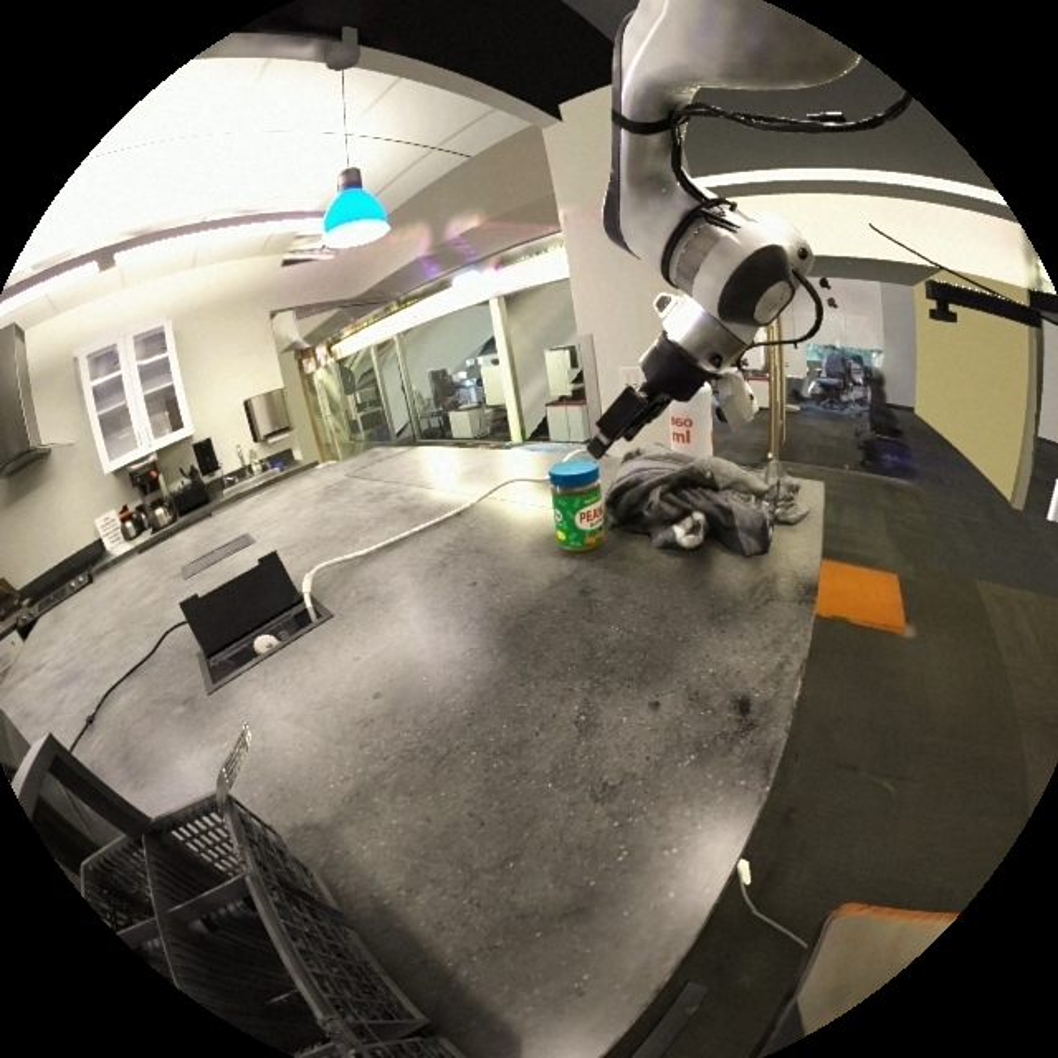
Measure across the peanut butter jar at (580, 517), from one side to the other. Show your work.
Actual size ≈ 7.2 cm
Opposite edges: (554, 521), (603, 515)
Size in pixels = sqrt((603 - 554)^2 + (521 - 515)^2) = 49 px
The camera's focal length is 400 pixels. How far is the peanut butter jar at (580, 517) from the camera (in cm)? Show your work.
Distance from the camera = focal length * actual size / size in pixels = 400 * 7.2 / 49 = 58.8 cm
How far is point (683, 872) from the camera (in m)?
0.180
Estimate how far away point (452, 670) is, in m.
0.403
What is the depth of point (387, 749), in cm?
31.1
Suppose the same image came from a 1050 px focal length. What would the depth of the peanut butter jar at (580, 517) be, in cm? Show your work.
Distance from the camera = focal length * actual size / size in pixels = 1050 * 7.2 / 49 = 154.3 cm
